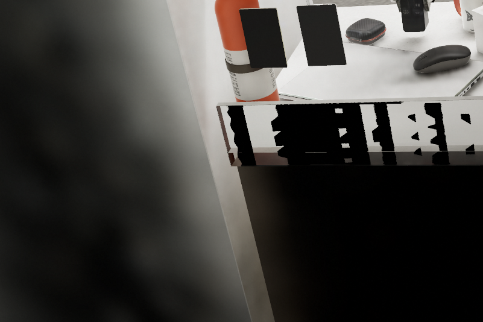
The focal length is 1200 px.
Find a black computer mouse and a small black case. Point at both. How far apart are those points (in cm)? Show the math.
Black computer mouse: pixel (429, 58), depth: about 232.7 cm
Small black case: pixel (364, 30), depth: about 253.2 cm
Difference in the image plane: about 13.3 cm
Depth difference = 253.2 - 232.7 = 20.5 cm
Distance = sqrt(difference in the image plane^2 + depth difference^2) = sqrt(13.3^2 + 20.5^2) = 24.4 cm
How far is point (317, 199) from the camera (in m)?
2.25
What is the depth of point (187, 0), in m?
2.24
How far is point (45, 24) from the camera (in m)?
2.26
